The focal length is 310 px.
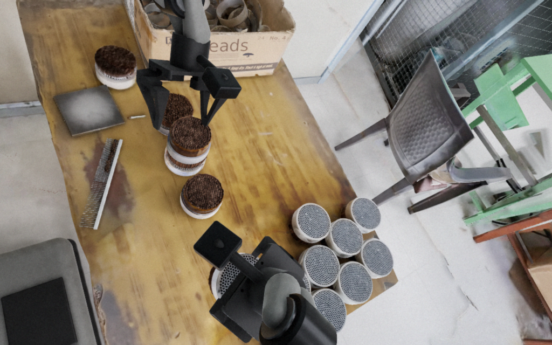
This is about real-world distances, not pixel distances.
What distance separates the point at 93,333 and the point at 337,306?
31.47 inches

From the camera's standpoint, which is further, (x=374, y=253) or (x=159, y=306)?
(x=374, y=253)

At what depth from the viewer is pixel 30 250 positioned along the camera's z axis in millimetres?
962

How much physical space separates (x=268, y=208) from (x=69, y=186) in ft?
1.278

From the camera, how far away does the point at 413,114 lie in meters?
1.376

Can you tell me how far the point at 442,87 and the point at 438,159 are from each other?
0.306 m

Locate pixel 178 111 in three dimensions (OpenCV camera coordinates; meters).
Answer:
(-0.209, -0.130, 0.671)

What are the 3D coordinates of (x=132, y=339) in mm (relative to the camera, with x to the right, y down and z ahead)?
(-235, 274, 511)

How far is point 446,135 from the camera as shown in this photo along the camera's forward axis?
119.6cm

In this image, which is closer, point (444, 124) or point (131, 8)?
point (131, 8)

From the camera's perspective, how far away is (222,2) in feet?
2.818

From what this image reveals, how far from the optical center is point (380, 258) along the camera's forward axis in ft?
2.286

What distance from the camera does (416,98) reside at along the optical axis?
4.392 feet

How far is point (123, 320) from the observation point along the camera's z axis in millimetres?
517

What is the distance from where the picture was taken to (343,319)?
1.984 feet

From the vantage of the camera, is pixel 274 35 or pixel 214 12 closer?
pixel 274 35

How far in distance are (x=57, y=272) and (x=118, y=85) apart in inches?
25.86

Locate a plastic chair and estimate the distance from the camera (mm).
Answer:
[422,135], 1336 mm

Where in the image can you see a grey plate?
[77, 114]
